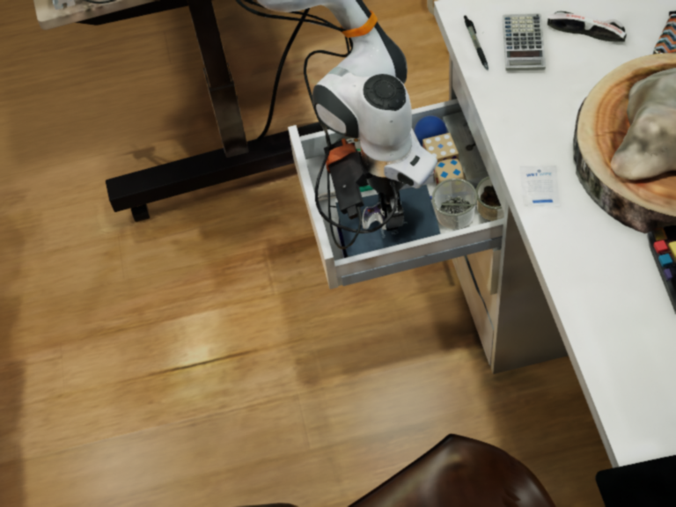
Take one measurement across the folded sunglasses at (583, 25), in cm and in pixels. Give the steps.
True span ≈ 13.8 cm
Edges: (547, 20), (624, 32)
Span in pixels = √((624 − 547)² + (32 − 20)²) = 78 px
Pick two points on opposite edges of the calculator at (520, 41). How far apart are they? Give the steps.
True span ≈ 7.2 cm
Edges: (503, 43), (543, 40)
Span in pixels = √((543 − 503)² + (43 − 40)²) = 40 px
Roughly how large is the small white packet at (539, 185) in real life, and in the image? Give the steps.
True span ≈ 5.9 cm
Edges: (522, 187), (558, 184)
Span in pixels = √((558 − 522)² + (187 − 184)²) = 36 px
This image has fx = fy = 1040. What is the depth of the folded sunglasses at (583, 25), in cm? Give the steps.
Depth = focal length × true span ÷ span in pixels = 1040 × 13.8 ÷ 78 = 184.0 cm
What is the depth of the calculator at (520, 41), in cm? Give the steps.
Depth = focal length × true span ÷ span in pixels = 1040 × 7.2 ÷ 40 = 187.2 cm
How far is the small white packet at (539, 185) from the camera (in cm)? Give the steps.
Depth = focal length × true span ÷ span in pixels = 1040 × 5.9 ÷ 36 = 170.4 cm
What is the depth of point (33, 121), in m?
2.89
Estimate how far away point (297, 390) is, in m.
2.36
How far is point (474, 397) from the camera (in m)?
2.31
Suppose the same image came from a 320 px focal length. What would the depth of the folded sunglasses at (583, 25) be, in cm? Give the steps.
Depth = focal length × true span ÷ span in pixels = 320 × 13.8 ÷ 78 = 56.6 cm
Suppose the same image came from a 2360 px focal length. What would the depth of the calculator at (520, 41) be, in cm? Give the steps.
Depth = focal length × true span ÷ span in pixels = 2360 × 7.2 ÷ 40 = 424.8 cm
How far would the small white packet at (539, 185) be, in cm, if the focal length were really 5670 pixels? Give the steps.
Depth = focal length × true span ÷ span in pixels = 5670 × 5.9 ÷ 36 = 929.2 cm
